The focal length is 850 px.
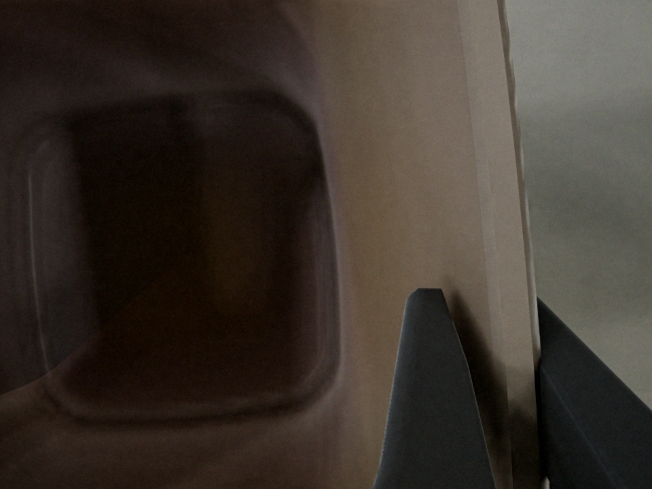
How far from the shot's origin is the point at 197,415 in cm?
34.2

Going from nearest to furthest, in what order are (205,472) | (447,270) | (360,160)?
(447,270), (360,160), (205,472)

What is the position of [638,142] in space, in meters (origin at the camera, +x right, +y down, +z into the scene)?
(0.122, -0.040, 0.336)

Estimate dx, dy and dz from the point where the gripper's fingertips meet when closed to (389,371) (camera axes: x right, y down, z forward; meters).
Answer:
(-0.005, 0.012, 0.052)

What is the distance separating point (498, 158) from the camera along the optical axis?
0.247ft

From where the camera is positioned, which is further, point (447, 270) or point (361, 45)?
point (361, 45)

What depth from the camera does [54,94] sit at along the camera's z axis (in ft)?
1.053

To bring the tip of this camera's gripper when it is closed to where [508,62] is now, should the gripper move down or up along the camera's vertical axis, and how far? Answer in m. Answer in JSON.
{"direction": "up", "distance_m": 0.026}

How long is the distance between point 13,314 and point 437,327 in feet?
0.963

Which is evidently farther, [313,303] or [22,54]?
[313,303]

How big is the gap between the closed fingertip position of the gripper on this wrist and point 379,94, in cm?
4.8

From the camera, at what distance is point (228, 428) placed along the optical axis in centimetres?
33.1

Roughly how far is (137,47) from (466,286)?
0.225 m

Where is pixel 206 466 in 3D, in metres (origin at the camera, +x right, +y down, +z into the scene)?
(-0.040, 0.074, 0.286)

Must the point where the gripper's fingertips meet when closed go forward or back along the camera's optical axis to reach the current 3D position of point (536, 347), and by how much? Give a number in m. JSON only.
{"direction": "back", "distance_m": 0.020}

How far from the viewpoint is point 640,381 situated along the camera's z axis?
33.2 cm

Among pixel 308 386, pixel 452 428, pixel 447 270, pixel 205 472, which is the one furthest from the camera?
pixel 308 386

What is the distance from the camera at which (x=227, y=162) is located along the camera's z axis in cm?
34.4

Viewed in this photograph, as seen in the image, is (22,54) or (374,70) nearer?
(374,70)

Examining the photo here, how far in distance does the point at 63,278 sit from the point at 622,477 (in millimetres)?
317

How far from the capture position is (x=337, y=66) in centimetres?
18.0

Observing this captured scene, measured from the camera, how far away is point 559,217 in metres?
0.337

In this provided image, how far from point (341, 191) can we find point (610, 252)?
0.165 m

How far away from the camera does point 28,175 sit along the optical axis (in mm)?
350

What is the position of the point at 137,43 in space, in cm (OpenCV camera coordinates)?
(-6.2, -6.6, 28.1)

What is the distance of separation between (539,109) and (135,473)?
0.205 m
